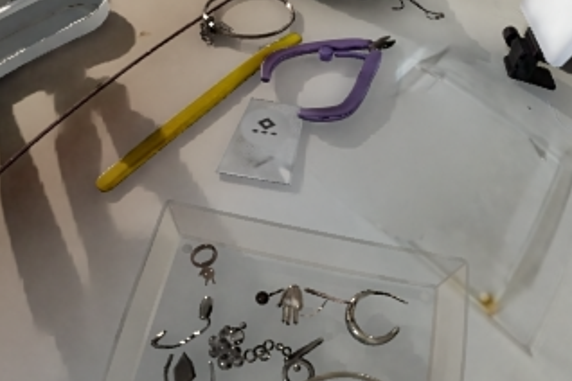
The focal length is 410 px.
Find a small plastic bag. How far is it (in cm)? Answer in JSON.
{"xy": [272, 142], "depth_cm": 21.4}
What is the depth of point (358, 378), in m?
0.146
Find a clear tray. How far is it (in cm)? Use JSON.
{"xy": [412, 376], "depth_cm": 14.9}
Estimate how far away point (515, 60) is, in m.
0.239
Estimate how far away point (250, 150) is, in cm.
21.1
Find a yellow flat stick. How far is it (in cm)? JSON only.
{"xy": [171, 124], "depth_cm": 21.9}
